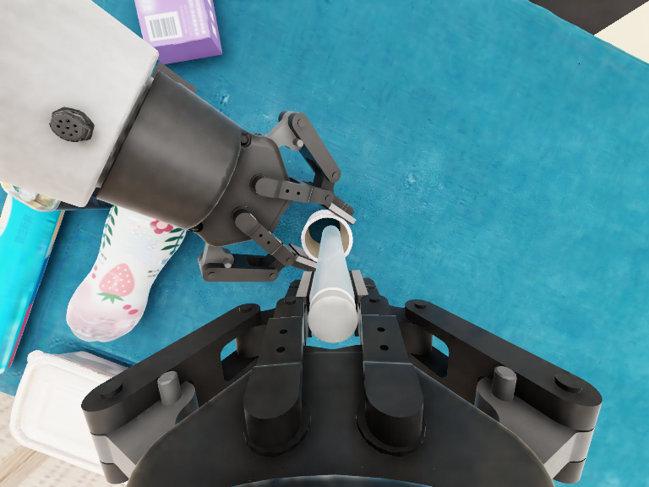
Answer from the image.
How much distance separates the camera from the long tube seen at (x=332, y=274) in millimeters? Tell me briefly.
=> It's 128 mm away.
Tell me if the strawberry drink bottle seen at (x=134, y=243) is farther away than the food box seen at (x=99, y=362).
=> No
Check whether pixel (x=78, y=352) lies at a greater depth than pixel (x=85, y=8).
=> Yes
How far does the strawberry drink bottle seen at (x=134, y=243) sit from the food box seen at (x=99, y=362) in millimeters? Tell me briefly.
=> Around 201 mm, point to point.
